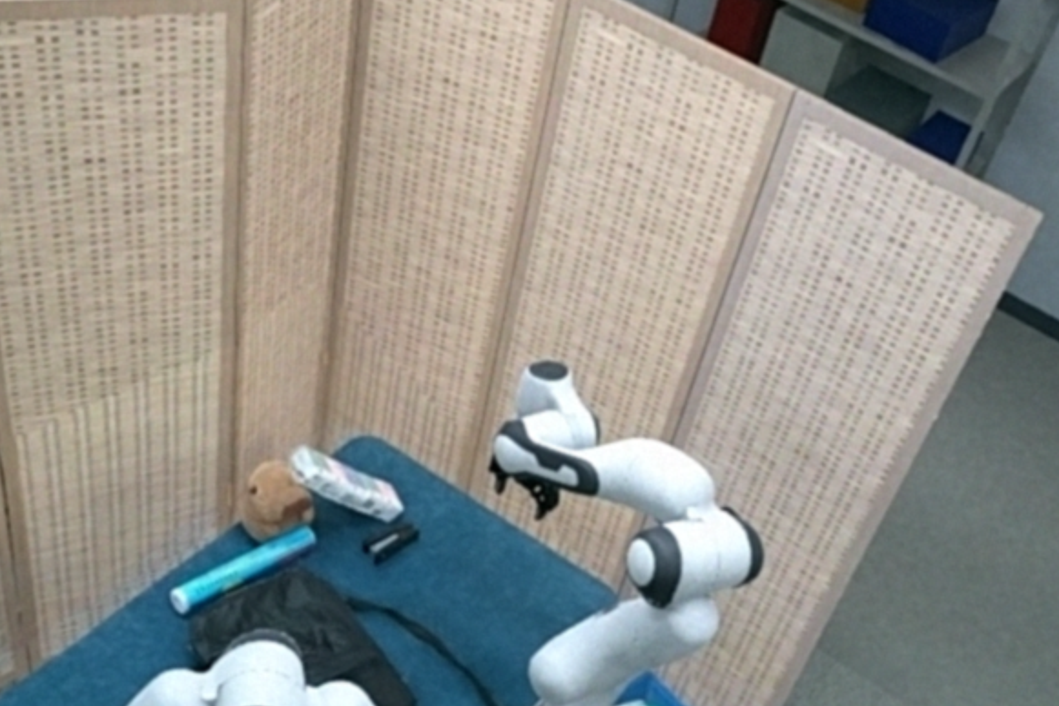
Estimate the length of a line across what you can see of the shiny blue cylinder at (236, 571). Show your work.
Actual size ≈ 30.0 cm
Edge pixels: (173, 604), (312, 534)
Apparent size = sqrt((312 - 173)^2 + (604 - 534)^2) = 156 px
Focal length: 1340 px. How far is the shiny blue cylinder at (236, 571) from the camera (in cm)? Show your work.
Depth = focal length * actual size / apparent size = 1340 * 30.0 / 156 = 257.7 cm
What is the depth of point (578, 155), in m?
2.741
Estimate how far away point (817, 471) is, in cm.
284.0
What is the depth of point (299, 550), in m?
2.660
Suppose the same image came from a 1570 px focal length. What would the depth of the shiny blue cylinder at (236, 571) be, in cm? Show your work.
Depth = focal length * actual size / apparent size = 1570 * 30.0 / 156 = 301.9 cm
